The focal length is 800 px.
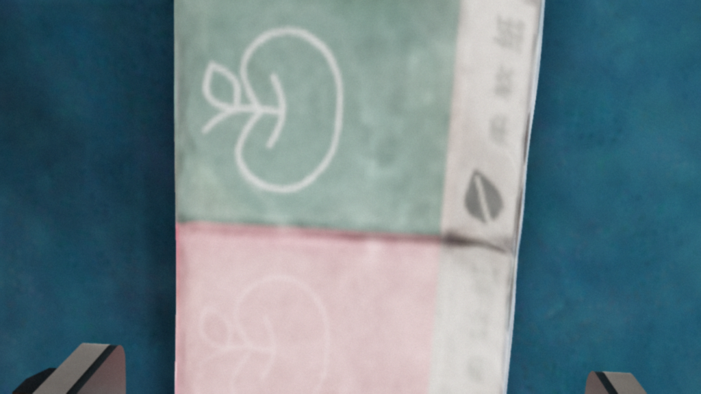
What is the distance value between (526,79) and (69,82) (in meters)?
0.12

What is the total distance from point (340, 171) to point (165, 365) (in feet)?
0.31

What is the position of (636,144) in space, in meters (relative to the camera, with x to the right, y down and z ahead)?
(0.075, -0.014, 0.209)

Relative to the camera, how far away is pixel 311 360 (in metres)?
0.18

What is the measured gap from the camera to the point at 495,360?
17.6 cm

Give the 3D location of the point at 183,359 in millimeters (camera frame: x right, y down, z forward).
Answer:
(-38, 37, 180)

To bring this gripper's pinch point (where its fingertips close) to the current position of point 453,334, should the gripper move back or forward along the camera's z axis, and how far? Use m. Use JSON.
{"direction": "forward", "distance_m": 0.022}

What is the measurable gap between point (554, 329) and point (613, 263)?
0.02m

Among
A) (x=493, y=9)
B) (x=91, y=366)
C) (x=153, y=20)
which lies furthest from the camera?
(x=153, y=20)

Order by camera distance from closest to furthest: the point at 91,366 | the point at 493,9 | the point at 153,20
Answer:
the point at 91,366 < the point at 493,9 < the point at 153,20

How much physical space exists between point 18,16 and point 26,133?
31 millimetres

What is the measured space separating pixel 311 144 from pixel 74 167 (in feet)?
0.27

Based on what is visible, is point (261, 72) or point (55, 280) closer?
point (261, 72)

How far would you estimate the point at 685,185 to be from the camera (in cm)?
21.1

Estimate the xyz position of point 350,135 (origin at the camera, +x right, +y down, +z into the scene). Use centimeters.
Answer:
(0.0, -1.3, 16.7)

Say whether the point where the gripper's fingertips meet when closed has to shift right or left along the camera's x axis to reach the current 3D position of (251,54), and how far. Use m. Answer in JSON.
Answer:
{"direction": "left", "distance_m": 0.021}

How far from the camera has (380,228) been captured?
172mm

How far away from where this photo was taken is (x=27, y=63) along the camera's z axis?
8.31 inches

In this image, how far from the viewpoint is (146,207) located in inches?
8.57

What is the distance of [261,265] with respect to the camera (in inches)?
6.82

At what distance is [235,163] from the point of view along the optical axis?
6.65 inches

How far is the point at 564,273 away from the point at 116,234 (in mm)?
123

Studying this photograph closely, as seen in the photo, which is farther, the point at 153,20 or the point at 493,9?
the point at 153,20

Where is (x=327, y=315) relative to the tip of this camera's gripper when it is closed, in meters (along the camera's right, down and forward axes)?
(-0.006, -0.012, 0.022)

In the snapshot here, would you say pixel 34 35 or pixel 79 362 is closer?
pixel 79 362

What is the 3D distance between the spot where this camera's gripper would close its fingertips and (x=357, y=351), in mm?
23

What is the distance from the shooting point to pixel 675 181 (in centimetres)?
21.1
